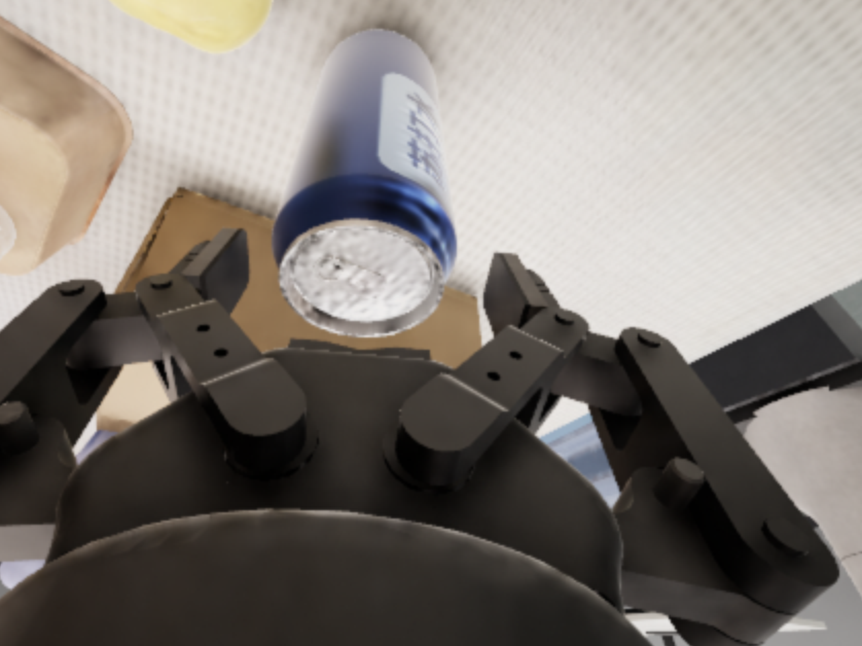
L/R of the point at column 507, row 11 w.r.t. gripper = Right
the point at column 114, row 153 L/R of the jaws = Left
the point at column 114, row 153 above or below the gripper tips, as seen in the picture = Above
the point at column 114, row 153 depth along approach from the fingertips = 13.6 cm
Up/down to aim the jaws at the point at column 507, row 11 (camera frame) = Up
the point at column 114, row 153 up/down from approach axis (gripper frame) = 0.7 cm up
